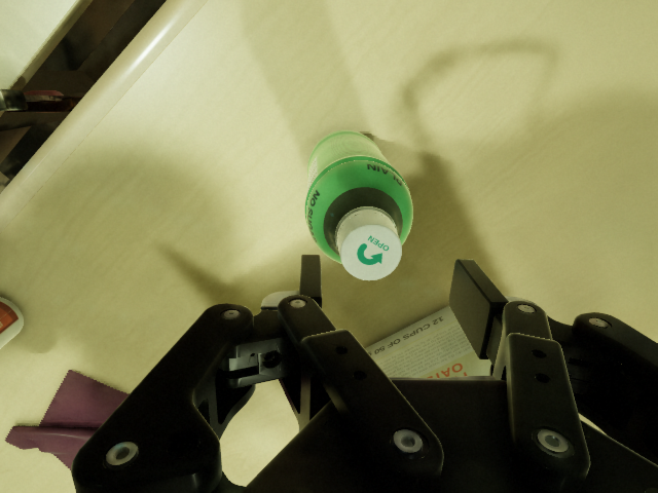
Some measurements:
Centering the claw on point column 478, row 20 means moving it eleven centimetres right and twelve centimetres up.
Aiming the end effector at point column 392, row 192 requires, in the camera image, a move up.
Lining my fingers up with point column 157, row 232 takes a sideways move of eighteen centimetres left.
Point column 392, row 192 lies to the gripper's right.
